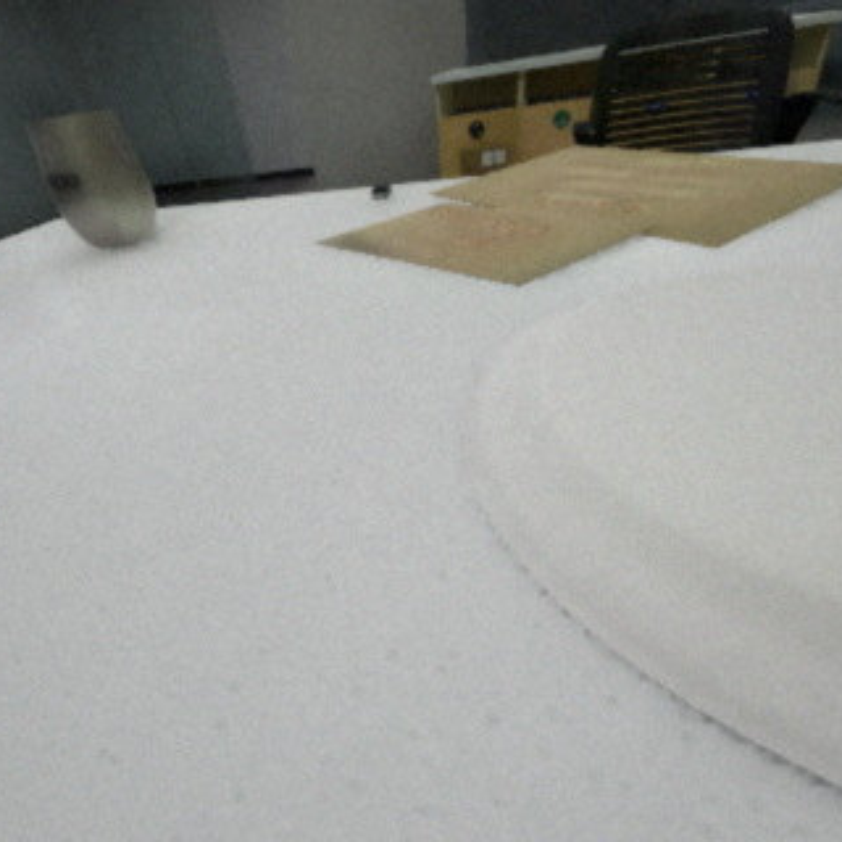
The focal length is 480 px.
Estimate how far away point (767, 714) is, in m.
0.090
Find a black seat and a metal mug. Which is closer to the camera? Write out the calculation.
Black seat: pixel (590, 135), depth ≈ 113.1 cm
Metal mug: pixel (106, 211), depth ≈ 44.3 cm
Compare the depths: 44.3 < 113.1
Closer: metal mug
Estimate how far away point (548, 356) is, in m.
0.172
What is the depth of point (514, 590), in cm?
12.0
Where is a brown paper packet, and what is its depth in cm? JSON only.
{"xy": [764, 188], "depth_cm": 33.9}
